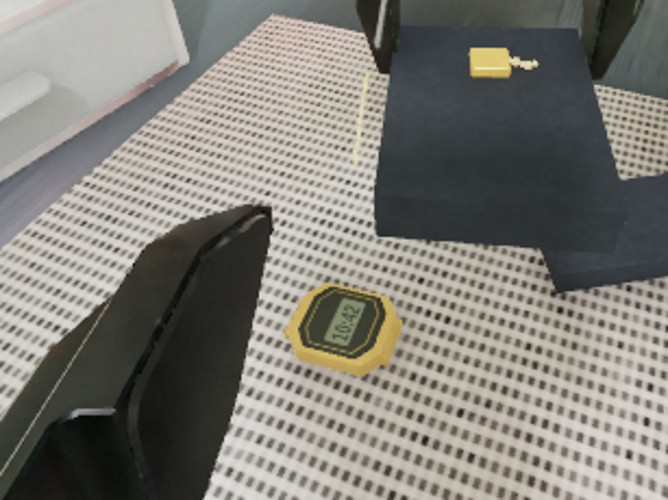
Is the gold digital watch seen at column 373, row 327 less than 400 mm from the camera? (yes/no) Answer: yes
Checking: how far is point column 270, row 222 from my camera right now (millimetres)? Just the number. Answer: 111
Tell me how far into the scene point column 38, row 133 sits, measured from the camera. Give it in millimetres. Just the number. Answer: 316
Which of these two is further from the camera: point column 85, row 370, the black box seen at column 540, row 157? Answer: black box seen at column 540, row 157
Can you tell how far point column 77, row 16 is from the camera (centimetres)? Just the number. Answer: 30.4
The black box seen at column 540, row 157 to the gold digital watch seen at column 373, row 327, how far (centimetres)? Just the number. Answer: 12.2
